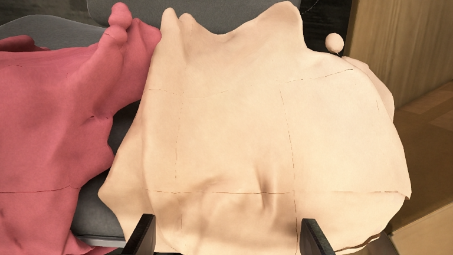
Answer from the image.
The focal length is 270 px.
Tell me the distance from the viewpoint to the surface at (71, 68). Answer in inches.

7.2

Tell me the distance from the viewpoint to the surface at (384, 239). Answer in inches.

12.2

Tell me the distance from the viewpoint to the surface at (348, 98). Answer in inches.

8.1

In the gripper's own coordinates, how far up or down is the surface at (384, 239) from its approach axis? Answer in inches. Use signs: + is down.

3.8

